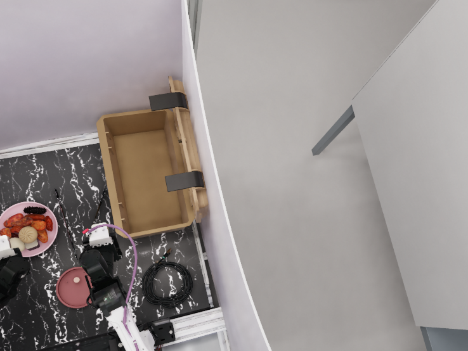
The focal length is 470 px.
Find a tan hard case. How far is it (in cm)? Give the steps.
Position in the image: (140, 173)
Endpoints: (141, 110), (165, 232)
Size in pixels = √((165 - 141)² + (232 - 110)²) = 124 px
Physical size ≈ 45.9 cm
Depth = focal length × physical size / size in pixels = 470 × 45.9 / 124 = 174.0 cm
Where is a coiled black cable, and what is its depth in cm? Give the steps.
Position in the image: (158, 264)
Endpoints: (147, 300), (185, 267)
Size in pixels = √((185 - 147)² + (300 - 267)²) = 50 px
Physical size ≈ 18.1 cm
Depth = focal length × physical size / size in pixels = 470 × 18.1 / 50 = 170.1 cm
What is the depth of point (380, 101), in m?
1.934
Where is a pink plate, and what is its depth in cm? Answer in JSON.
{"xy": [52, 235], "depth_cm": 169.0}
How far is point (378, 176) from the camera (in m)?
2.080
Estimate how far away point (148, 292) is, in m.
1.727
